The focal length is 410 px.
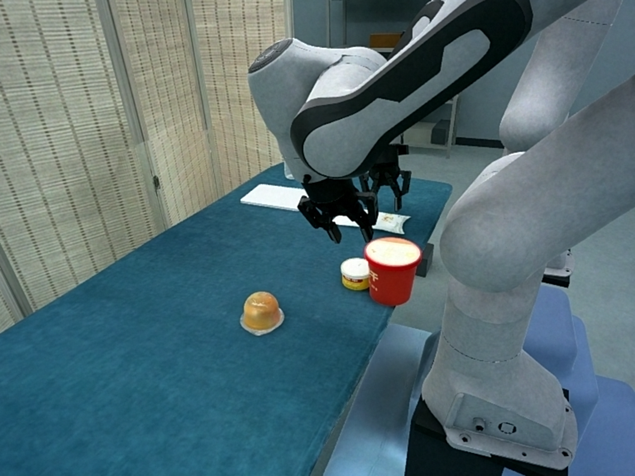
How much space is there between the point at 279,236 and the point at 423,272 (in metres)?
1.274

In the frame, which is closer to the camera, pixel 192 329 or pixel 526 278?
pixel 526 278

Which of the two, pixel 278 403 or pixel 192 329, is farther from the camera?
pixel 192 329

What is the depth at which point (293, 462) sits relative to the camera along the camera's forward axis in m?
0.590

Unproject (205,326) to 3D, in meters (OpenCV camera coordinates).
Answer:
(-0.231, 0.183, 0.848)

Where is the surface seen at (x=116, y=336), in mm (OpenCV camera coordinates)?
(-406, 199, 831)

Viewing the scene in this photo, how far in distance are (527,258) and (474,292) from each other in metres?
0.146

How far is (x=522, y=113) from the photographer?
787mm

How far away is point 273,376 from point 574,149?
0.571 metres

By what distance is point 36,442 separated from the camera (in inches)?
24.82

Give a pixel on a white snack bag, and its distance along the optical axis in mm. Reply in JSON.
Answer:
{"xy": [384, 221], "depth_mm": 1189}

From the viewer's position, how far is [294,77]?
0.494 meters

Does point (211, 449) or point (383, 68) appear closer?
point (383, 68)

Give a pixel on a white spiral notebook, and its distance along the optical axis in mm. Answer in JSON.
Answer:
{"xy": [278, 198], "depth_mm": 1382}

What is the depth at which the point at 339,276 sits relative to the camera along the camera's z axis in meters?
0.990

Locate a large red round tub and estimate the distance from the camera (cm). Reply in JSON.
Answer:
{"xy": [384, 288], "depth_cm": 86.5}

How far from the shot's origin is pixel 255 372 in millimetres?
738

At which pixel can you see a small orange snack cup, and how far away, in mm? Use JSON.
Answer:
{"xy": [260, 311], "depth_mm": 819}

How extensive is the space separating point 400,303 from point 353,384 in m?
0.240

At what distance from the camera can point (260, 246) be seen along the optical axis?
112.5 centimetres

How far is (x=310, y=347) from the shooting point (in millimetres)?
787
